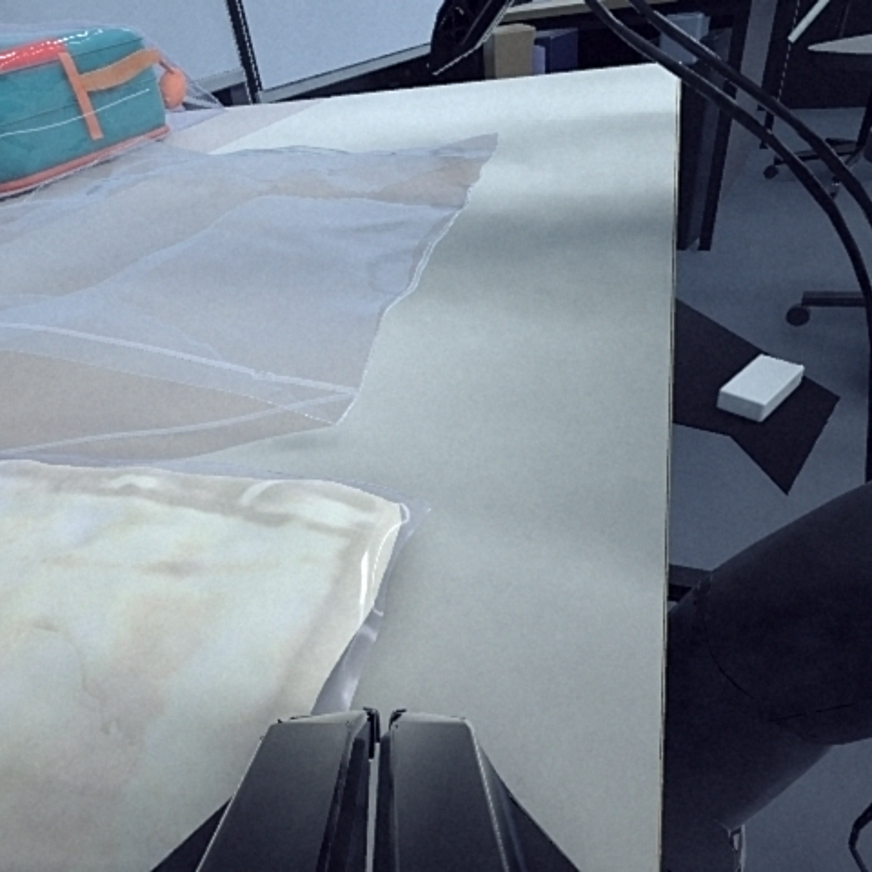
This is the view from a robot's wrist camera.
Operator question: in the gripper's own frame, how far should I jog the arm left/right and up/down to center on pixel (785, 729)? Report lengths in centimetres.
The gripper should go 21.8cm to the right and 12.9cm down.
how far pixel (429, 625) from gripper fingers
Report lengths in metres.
That's about 0.040m.
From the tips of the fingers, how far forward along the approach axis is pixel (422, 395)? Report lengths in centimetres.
Still 10.5cm.
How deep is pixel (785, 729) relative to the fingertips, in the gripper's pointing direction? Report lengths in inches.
10.5in or so.
